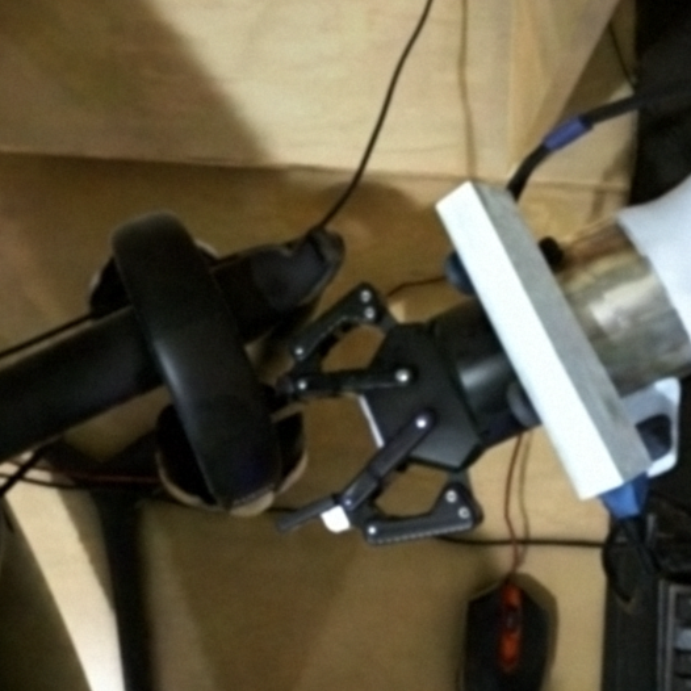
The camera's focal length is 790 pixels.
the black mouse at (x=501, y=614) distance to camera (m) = 0.642
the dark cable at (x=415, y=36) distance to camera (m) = 0.637
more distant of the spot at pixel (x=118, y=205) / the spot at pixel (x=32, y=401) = spot at pixel (x=118, y=205)
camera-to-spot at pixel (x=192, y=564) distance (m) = 0.687
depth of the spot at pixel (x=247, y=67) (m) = 0.765
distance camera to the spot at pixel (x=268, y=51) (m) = 0.769
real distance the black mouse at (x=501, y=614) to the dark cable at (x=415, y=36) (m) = 0.471
